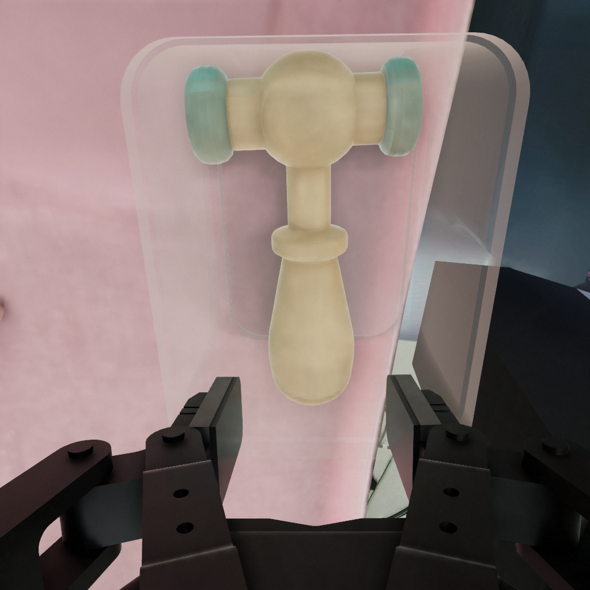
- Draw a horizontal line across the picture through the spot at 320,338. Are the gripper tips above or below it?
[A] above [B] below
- [B]
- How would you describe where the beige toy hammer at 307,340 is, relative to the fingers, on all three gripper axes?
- 0.2 centimetres left, 1.4 centimetres up, 2.9 centimetres forward
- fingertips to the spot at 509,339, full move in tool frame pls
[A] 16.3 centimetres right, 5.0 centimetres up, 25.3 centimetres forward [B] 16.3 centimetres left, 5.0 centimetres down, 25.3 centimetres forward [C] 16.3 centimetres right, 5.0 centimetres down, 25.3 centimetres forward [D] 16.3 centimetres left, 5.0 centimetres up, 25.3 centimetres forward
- [C]
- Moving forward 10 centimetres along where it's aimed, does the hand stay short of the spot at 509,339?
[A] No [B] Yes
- [B]
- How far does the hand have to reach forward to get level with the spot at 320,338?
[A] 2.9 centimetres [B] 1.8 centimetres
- [A]
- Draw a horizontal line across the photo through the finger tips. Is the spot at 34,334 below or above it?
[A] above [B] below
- [A]
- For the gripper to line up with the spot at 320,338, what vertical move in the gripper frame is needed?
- 1.4 centimetres up
